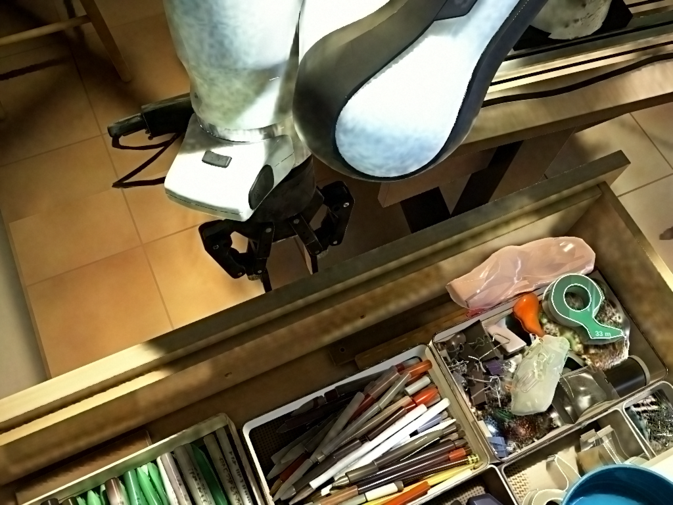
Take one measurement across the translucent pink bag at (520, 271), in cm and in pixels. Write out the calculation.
Actual size ≈ 5.7 cm
Edge pixels: (511, 245), (527, 291)
Size in the image = √((527 − 511)² + (291 − 245)²) = 49 px
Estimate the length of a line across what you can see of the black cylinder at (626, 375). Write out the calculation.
Actual size ≈ 3.3 cm
Edge pixels: (620, 365), (635, 390)
Size in the image = √((635 − 620)² + (390 − 365)²) = 29 px
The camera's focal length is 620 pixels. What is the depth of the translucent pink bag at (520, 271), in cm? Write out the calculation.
Distance from the camera = focal length × actual size ÷ size in the image = 620 × 5.7 ÷ 49 = 72.1 cm
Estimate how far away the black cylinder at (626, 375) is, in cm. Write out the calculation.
Distance from the camera = focal length × actual size ÷ size in the image = 620 × 3.3 ÷ 29 = 70.6 cm
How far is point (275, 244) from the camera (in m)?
1.58
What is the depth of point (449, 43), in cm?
29.5
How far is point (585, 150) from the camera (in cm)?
176.5
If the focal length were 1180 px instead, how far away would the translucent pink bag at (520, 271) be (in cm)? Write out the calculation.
Distance from the camera = focal length × actual size ÷ size in the image = 1180 × 5.7 ÷ 49 = 137.3 cm
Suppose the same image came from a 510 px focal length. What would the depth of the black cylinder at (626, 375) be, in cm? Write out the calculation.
Distance from the camera = focal length × actual size ÷ size in the image = 510 × 3.3 ÷ 29 = 58.0 cm
